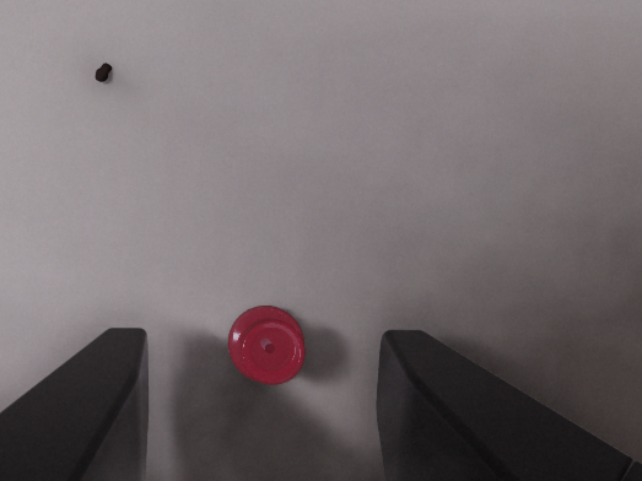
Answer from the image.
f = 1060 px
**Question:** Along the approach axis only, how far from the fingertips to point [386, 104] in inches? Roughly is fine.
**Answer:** around 1 in

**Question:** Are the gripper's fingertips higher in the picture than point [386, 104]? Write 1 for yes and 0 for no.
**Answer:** 0

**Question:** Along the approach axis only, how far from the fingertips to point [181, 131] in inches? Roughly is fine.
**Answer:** around 1 in

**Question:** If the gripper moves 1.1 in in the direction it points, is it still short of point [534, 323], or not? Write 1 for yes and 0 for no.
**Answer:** 0

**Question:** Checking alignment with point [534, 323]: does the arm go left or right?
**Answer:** right

